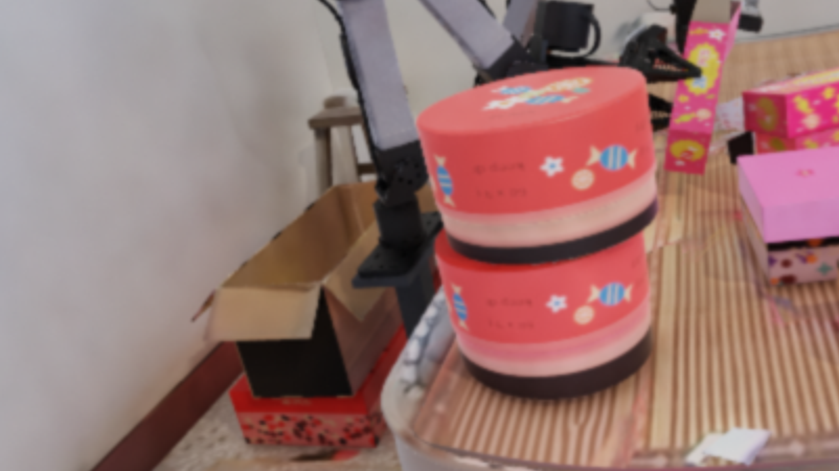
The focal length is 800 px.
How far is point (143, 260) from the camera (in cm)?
152.4
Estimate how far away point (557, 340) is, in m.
0.679
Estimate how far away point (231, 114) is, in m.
1.825
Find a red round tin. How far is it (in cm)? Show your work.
Position in the image: (545, 147)
Edges: (431, 186), (654, 149)
Size in pixels = sqrt((654 - 431)^2 + (186 - 149)^2) = 226 px
Physical size: about 18.8 cm
Depth = focal length * physical size / size in pixels = 800 * 18.8 / 226 = 66.5 cm
